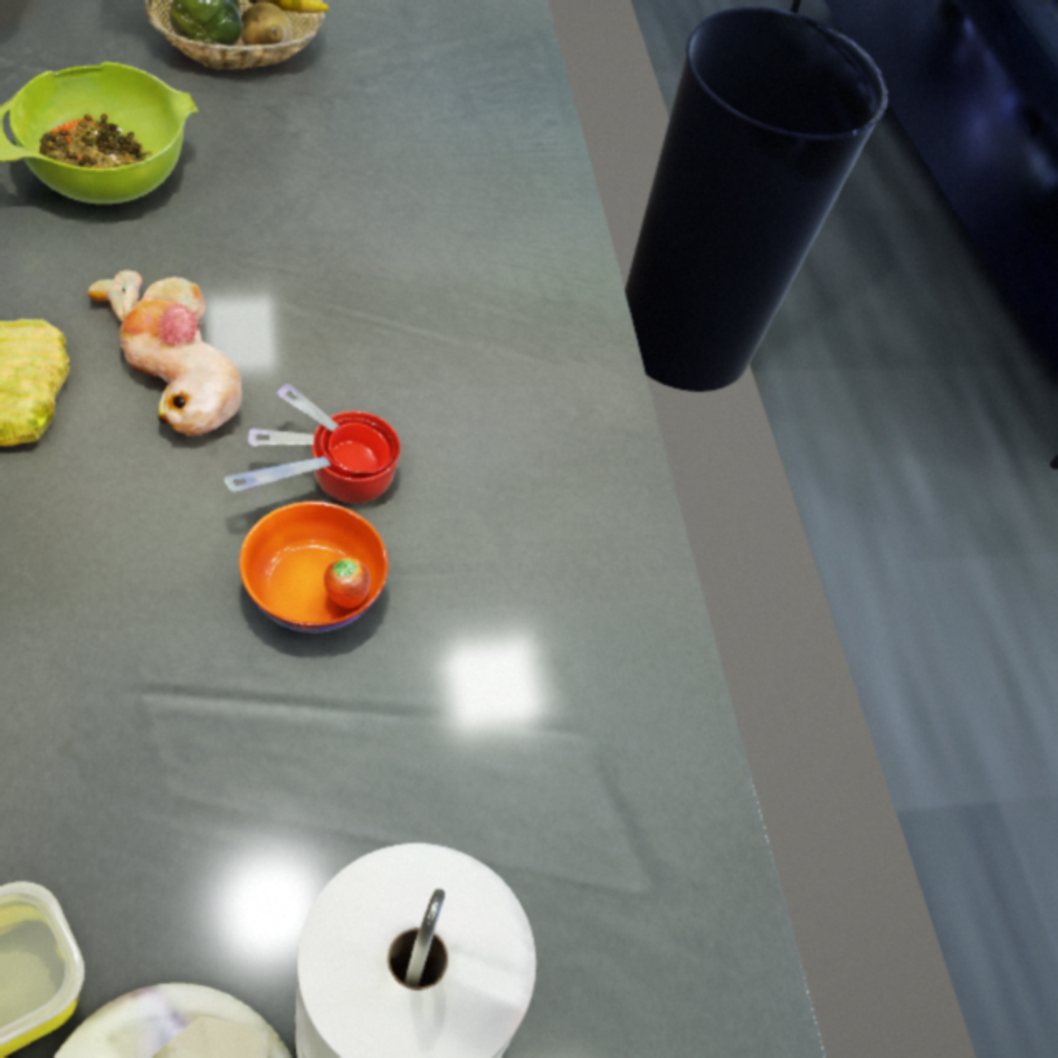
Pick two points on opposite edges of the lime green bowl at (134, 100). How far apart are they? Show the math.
Actual size ≈ 19.2 cm
Endpoints: (20, 91), (173, 167)
Size in pixels = √((173 - 20)² + (167 - 91)²) = 171 px
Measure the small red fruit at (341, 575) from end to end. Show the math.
Actual size ≈ 4.6 cm
Endpoints: (329, 563), (364, 598)
Size in pixels = √((364 - 329)² + (598 - 563)²) = 49 px
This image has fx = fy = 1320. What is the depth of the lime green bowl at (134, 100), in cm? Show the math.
Distance from the camera = focal length · actual size / size in pixels = 1320 · 19.2 / 171 = 148.2 cm
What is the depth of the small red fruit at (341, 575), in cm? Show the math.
Distance from the camera = focal length · actual size / size in pixels = 1320 · 4.6 / 49 = 123.9 cm
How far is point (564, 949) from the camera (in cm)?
113.5
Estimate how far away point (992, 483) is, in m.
2.759
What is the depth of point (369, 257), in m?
1.561
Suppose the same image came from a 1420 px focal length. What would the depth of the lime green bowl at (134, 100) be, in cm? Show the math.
Distance from the camera = focal length · actual size / size in pixels = 1420 · 19.2 / 171 = 159.4 cm
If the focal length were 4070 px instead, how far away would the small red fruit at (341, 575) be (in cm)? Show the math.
Distance from the camera = focal length · actual size / size in pixels = 4070 · 4.6 / 49 = 382.1 cm
